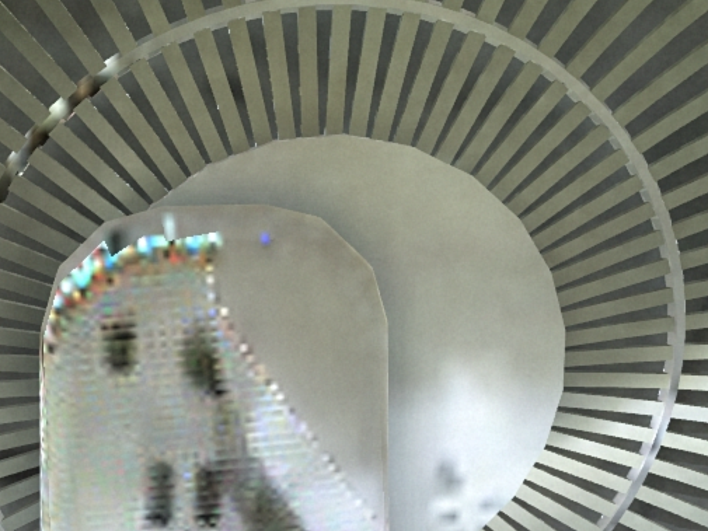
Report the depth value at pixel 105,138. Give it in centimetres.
14.0

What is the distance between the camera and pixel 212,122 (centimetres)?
14.3

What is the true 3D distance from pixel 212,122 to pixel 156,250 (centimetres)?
2.7

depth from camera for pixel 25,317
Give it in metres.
0.145

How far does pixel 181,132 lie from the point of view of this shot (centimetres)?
14.3

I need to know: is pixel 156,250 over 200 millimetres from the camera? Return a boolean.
false

